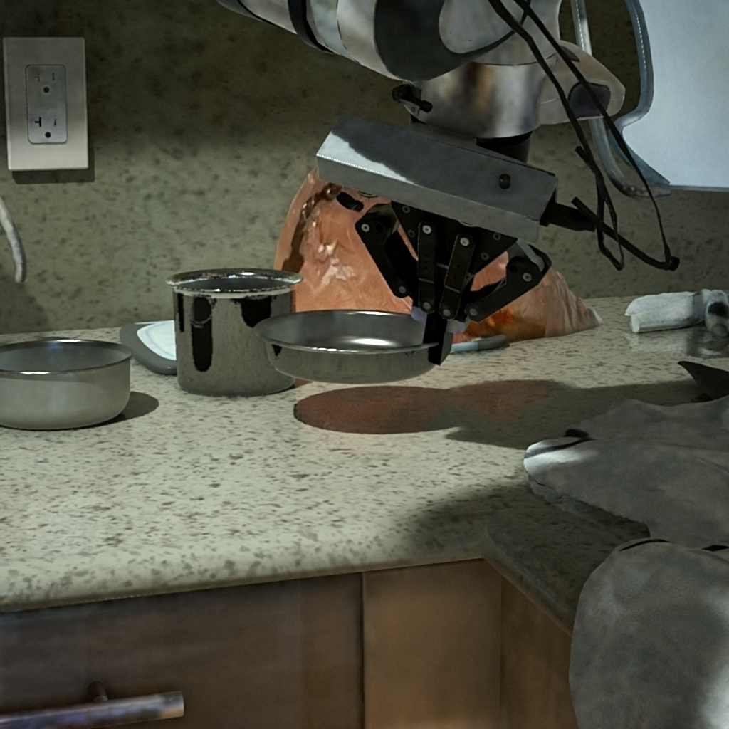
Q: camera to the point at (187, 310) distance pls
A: 110.2 centimeters.
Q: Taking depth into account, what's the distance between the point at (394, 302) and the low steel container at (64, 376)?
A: 34.0 centimeters.
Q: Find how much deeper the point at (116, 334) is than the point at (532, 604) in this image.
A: 51.7 centimeters.
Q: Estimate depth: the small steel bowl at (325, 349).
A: 96.2 centimeters.
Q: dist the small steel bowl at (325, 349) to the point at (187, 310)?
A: 17.8 centimeters.
